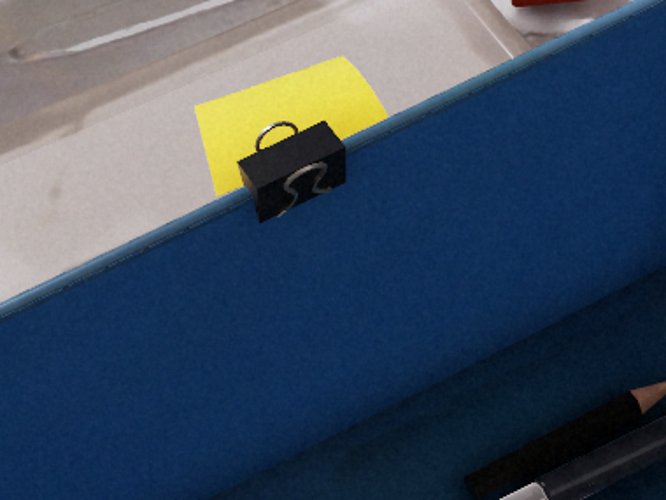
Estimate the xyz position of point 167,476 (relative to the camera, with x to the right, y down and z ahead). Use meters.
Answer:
(-0.041, 0.056, 0.524)

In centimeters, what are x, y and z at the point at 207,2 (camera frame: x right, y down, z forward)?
(-3.9, -7.7, 66.4)

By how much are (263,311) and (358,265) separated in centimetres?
2.6

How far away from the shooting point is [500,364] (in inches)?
21.82

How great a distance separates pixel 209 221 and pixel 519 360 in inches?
4.43

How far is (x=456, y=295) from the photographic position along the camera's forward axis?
536 mm

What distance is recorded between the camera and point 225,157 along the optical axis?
1.632ft

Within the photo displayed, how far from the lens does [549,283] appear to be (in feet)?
1.806

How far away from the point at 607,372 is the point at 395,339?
5.8 cm

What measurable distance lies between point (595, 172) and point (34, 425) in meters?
0.154

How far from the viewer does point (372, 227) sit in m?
0.506

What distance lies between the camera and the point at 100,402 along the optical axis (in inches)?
19.60

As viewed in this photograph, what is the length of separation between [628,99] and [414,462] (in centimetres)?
10.6

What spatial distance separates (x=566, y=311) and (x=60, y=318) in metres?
0.150

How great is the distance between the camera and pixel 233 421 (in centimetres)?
52.4

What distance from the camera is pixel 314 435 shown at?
21.34 inches

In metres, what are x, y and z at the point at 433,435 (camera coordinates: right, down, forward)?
(0.026, 0.048, 0.542)

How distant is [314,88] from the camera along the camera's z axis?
516mm
